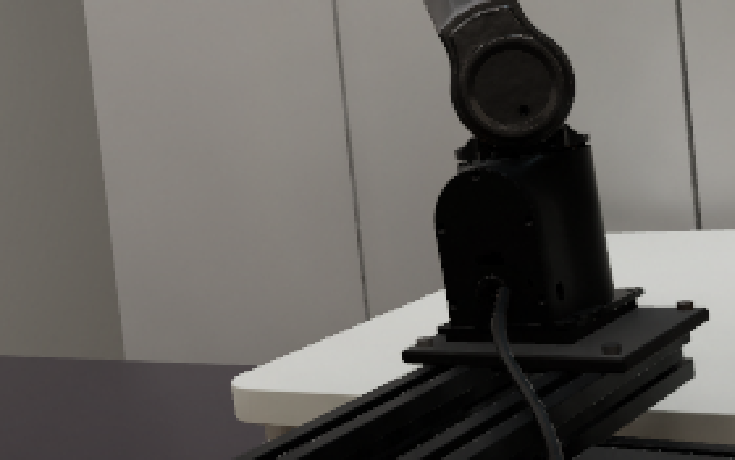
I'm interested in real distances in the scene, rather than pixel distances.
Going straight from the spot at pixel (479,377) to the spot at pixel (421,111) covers 33.9 inches.
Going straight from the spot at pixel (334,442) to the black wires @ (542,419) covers 3.6 inches.
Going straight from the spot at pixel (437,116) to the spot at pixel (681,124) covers 10.7 inches.
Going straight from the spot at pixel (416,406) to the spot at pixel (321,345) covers 15.8 inches.
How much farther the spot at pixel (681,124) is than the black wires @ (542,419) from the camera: 31.4 inches.
